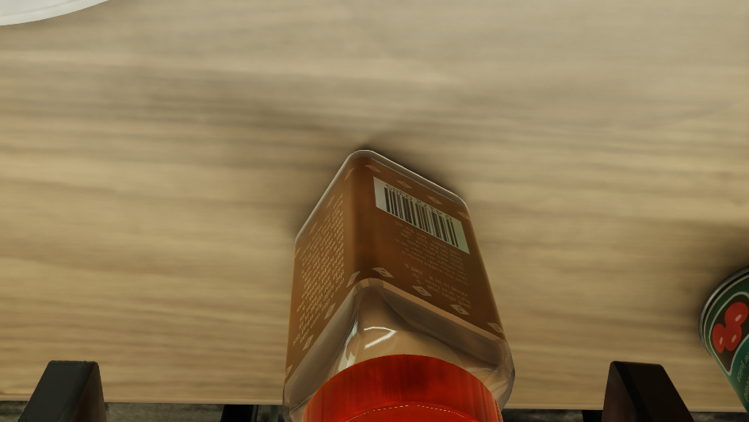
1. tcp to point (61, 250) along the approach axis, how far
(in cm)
12.4 cm
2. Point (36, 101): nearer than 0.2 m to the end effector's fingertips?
Yes
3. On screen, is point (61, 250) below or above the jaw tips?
Above
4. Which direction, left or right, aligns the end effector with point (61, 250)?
Left
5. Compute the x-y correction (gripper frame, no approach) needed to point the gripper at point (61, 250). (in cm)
Left: 9.3 cm, then down: 5.0 cm
